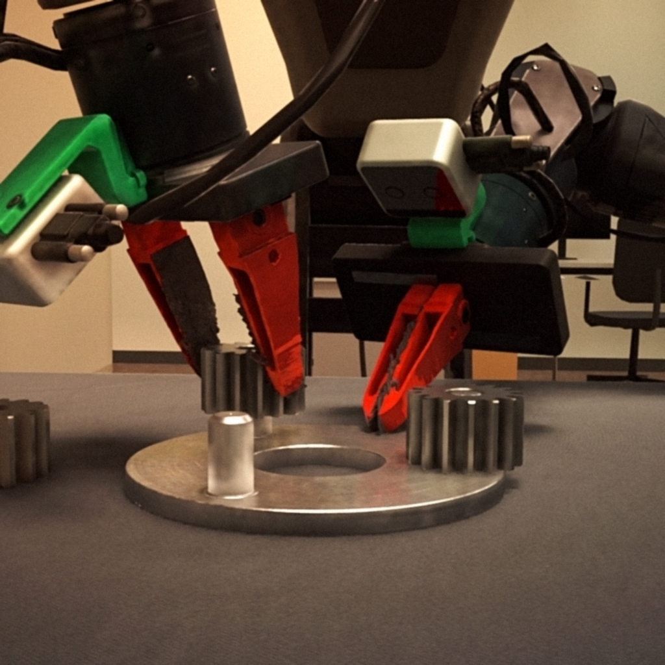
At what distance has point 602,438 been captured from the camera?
46.9 cm

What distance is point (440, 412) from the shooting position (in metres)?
0.372

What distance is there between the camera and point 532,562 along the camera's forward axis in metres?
0.297

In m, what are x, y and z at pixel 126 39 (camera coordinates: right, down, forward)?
(-0.069, -0.099, 0.356)

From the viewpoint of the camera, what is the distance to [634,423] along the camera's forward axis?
1.660ft

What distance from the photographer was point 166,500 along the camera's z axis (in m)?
0.337

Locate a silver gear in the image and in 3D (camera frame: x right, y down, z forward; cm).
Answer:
[485, 441], at (5.3, 3.8, 36.8)

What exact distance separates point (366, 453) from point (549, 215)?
0.188 m

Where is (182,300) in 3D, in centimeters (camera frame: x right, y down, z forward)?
(-6.1, -1.3, 43.0)

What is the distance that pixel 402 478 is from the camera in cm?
36.0

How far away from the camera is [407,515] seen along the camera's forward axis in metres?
0.325

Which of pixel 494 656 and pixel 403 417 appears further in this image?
pixel 403 417

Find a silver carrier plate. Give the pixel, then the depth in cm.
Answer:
[201, 491], 34.0 cm

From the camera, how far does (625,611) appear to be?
0.260 m

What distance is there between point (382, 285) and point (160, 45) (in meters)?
0.179

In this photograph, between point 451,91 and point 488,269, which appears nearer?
point 488,269

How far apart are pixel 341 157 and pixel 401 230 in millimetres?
83

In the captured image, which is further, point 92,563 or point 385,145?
point 385,145

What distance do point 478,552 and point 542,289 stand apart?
0.180m
